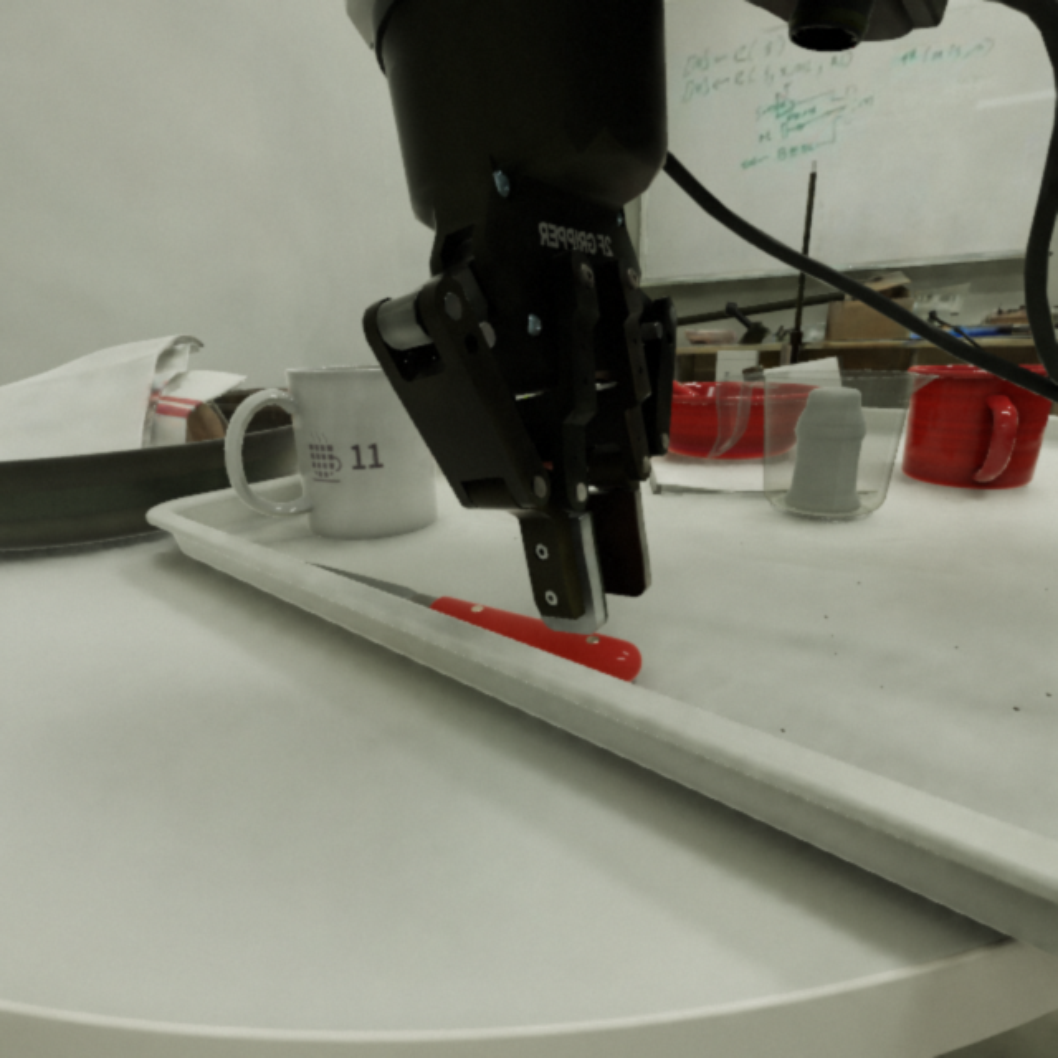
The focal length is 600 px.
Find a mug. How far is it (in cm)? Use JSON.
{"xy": [369, 476], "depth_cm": 33.1}
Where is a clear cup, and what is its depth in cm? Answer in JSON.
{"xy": [838, 412], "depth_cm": 32.3}
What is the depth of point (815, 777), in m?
0.116
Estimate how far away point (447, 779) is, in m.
0.161
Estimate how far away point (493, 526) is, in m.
0.361
